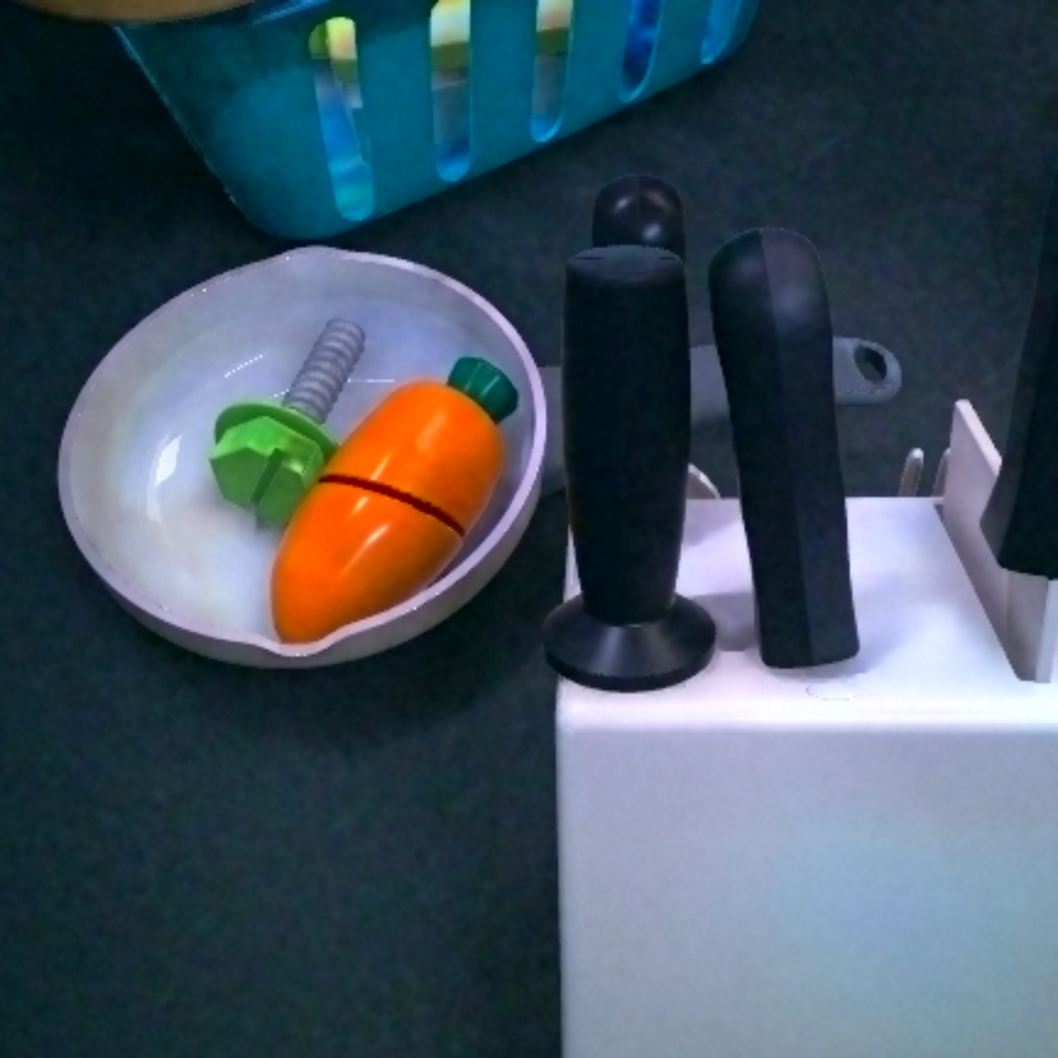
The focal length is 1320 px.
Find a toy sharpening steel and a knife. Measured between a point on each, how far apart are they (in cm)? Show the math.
Toy sharpening steel: at (635, 637), depth ≈ 16.8 cm
Knife: at (784, 532), depth ≈ 16.0 cm
Gap in the image plane ≈ 2.2 cm
Depth gap = 16.8 - 16.0 = 0.8 cm
Distance = √(gap in the image plane² + depth gap²) = √(2.2² + 0.8²) = 2.3 cm
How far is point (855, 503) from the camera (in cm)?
21.6
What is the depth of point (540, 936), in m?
0.286
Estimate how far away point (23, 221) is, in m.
0.408
